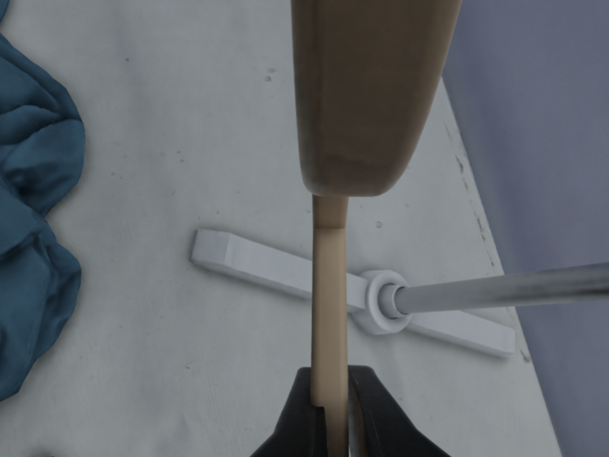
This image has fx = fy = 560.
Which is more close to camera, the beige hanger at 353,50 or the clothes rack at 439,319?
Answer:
the beige hanger
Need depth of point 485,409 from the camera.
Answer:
around 58.7 cm
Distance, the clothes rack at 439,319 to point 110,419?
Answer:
around 31.4 cm
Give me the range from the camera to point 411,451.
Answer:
around 7.0 cm
